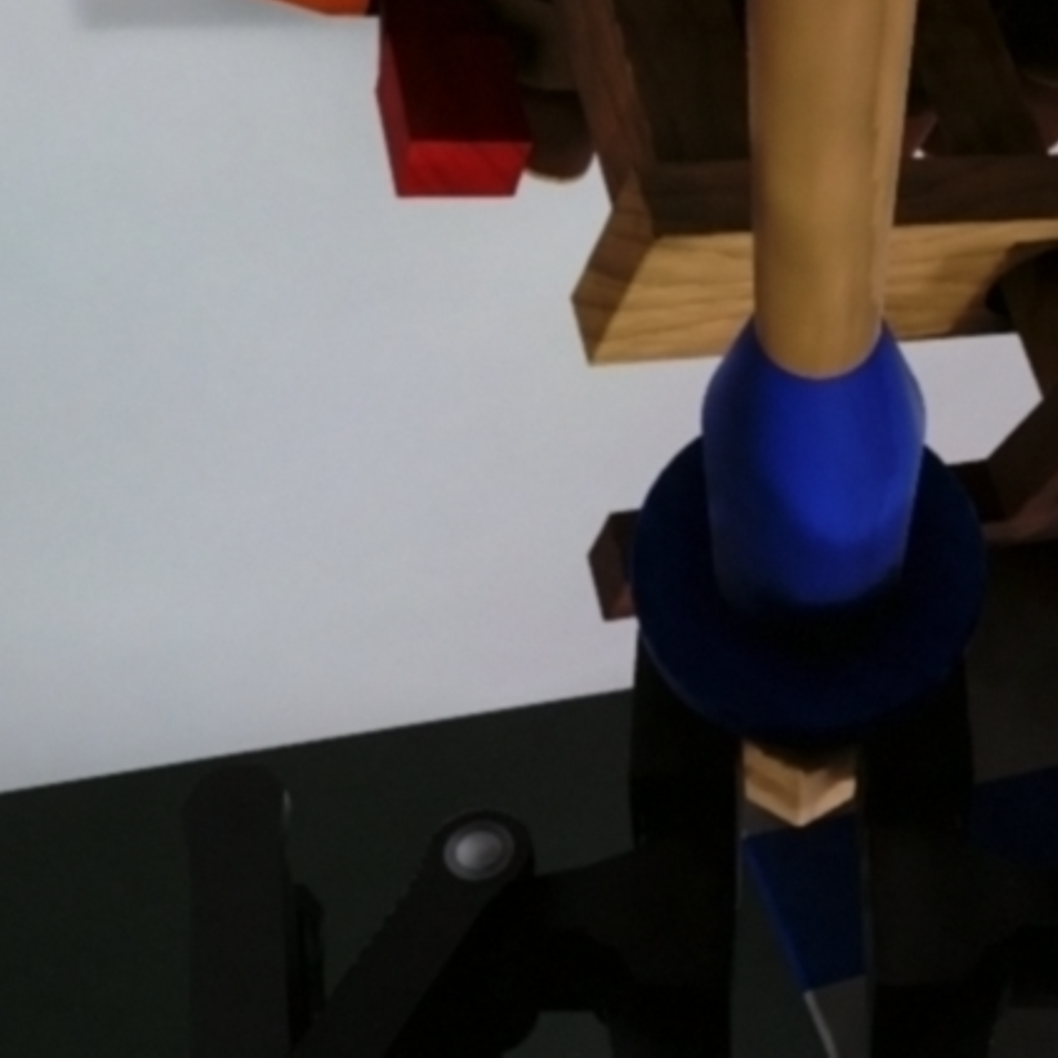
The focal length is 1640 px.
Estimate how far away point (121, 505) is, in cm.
36.0
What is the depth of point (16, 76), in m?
0.241
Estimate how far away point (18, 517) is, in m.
0.352
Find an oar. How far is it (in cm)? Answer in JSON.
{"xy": [764, 620], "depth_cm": 10.0}
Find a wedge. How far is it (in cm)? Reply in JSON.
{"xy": [452, 103], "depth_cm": 21.0}
